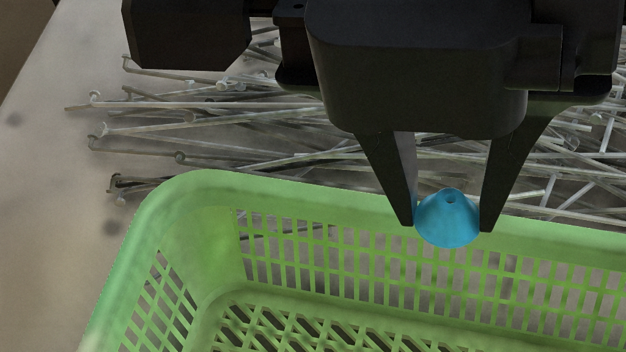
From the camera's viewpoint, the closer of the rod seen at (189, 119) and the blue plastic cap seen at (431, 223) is the blue plastic cap.
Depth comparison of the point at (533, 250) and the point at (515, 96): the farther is the point at (533, 250).
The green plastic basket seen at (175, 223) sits 0.41 m from the camera.
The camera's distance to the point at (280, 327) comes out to 0.44 m.
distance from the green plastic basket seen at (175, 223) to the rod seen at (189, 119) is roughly 0.07 m
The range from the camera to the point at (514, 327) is 0.43 m.
